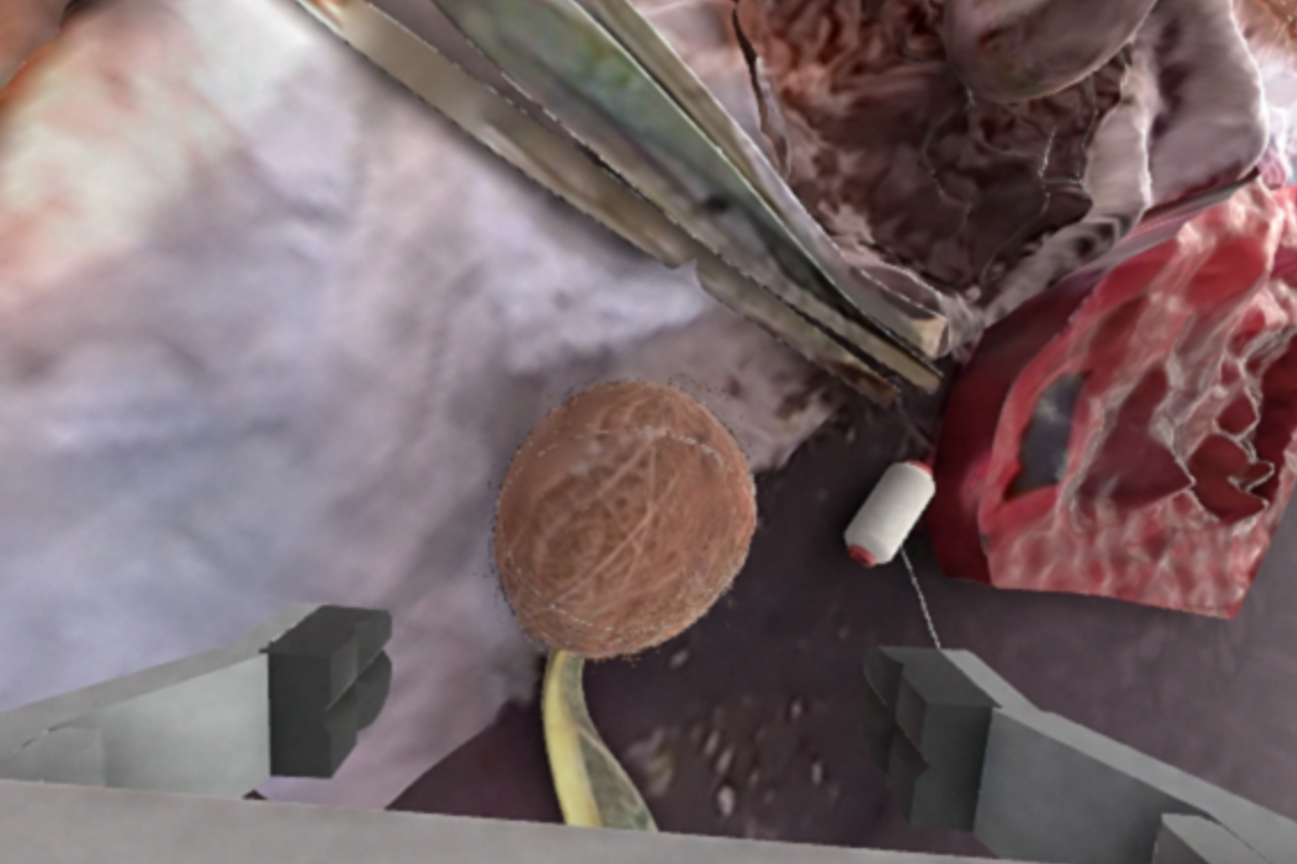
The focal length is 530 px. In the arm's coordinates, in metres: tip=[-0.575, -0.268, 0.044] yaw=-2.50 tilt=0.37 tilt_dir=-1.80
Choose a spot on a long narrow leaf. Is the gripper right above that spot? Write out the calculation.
Long narrow leaf: at (583, 191)
Going straight down, the gripper lands at: (578, 605)
Gap right in the picture: about 0.001 m
Gap up in the picture: about 0.137 m
Picture right, in the arm's axes = (cos(yaw), sin(yaw)) = (cos(-2.50), sin(-2.50)) = (-0.801, -0.598)
Picture up, in the arm's axes = (-sin(yaw), cos(yaw)) = (0.598, -0.801)
Move = gap right * picture right + gap up * picture up = 0.001 * (-0.801, -0.598) + 0.137 * (0.598, -0.801) = (0.081, -0.110) m
New position = tip + move = (-0.575, -0.268) + (0.081, -0.110) = (-0.494, -0.378) m
Length of the move = sqrt(0.081^2 + (-0.110)^2) = 0.137 m
Lined up (within 0.02 m)? 0.137 >= 0.02, so no
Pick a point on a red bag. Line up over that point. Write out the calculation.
Red bag: at (1126, 420)
Going straight down, the gripper lands at: (578, 605)
Gap right in the picture: about 0.300 m
Gap up in the picture: about 0.084 m
Picture right, in the arm's axes = (cos(yaw), sin(yaw)) = (cos(-2.50), sin(-2.50)) = (-0.801, -0.598)
Picture up, in the arm's axes = (-sin(yaw), cos(yaw)) = (0.598, -0.801)
Move = gap right * picture right + gap up * picture up = 0.300 * (-0.801, -0.598) + 0.084 * (0.598, -0.801) = (-0.190, -0.247) m
New position = tip + move = (-0.575, -0.268) + (-0.190, -0.247) = (-0.765, -0.515) m
Length of the move = sqrt((-0.190)^2 + (-0.247)^2) = 0.312 m
Lined up before the move (within 0.02 m)? 0.312 >= 0.02, so no
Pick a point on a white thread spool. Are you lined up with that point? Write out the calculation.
White thread spool: at (876, 516)
Going straight down, the gripper lands at: (578, 605)
Gap right in the picture: about 0.149 m
Gap up in the picture: about 0.025 m
Picture right, in the arm's axes = (cos(yaw), sin(yaw)) = (cos(-2.50), sin(-2.50)) = (-0.801, -0.598)
Picture up, in the arm's axes = (-sin(yaw), cos(yaw)) = (0.598, -0.801)
Move = gap right * picture right + gap up * picture up = 0.149 * (-0.801, -0.598) + 0.025 * (0.598, -0.801) = (-0.104, -0.109) m
New position = tip + move = (-0.575, -0.268) + (-0.104, -0.109) = (-0.679, -0.377) m
Length of the move = sqrt((-0.104)^2 + (-0.109)^2) = 0.151 m
Lined up (within 0.02 m)? 0.151 >= 0.02, so no
